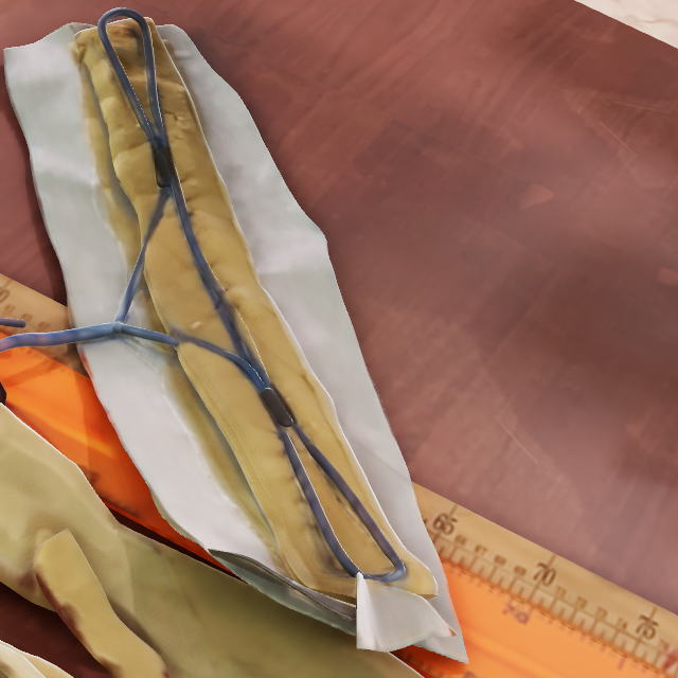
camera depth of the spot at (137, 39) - 37 inches
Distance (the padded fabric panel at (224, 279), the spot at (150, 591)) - 7 inches
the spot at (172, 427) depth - 31 inches
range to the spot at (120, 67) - 36 inches
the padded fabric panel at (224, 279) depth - 33 inches
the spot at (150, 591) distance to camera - 29 inches
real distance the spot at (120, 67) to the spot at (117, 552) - 12 inches
